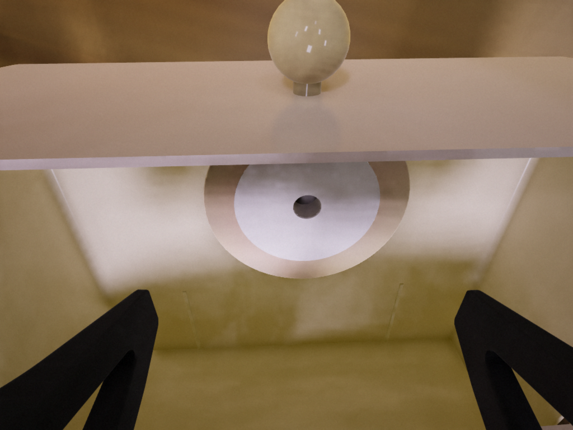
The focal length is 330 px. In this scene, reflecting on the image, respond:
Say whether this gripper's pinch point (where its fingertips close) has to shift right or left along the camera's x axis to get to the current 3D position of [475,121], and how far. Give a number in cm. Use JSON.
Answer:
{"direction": "right", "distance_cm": 3.2}

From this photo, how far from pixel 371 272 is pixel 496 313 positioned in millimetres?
105

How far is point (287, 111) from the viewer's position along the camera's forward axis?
0.07m

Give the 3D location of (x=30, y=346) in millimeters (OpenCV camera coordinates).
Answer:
(-98, 51, 127)

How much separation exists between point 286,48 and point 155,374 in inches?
7.93

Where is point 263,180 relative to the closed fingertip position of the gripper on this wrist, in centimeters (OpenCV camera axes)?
(-1.4, -3.8, 2.6)

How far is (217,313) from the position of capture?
19.6 centimetres

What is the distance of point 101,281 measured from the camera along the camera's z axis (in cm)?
17.6

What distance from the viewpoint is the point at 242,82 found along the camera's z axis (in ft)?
0.31

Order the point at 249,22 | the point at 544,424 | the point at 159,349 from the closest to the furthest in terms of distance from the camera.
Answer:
the point at 544,424 < the point at 249,22 < the point at 159,349

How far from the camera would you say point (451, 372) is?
0.20 meters

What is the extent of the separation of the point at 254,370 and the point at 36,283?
0.13 m

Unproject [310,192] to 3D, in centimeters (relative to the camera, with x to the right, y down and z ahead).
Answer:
(0.9, -0.8, 12.3)

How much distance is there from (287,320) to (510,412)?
138mm

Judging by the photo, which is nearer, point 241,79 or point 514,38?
point 241,79

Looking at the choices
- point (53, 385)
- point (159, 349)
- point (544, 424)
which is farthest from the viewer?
point (159, 349)

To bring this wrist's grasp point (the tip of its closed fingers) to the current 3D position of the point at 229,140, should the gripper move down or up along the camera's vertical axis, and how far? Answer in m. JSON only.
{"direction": "up", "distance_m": 0.039}

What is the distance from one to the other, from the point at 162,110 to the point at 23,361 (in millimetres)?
116

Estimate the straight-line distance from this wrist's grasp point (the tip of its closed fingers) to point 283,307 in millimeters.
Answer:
106

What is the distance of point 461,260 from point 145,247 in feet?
0.54

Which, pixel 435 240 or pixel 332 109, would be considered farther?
pixel 435 240

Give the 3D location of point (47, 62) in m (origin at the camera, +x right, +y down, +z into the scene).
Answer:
(-0.149, -0.095, 0.206)

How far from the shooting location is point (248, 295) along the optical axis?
0.616 ft

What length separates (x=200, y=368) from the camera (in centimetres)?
20.3

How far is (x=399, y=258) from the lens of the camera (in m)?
0.18

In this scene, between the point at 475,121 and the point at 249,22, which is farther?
the point at 249,22

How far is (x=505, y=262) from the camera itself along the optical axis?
0.540ft
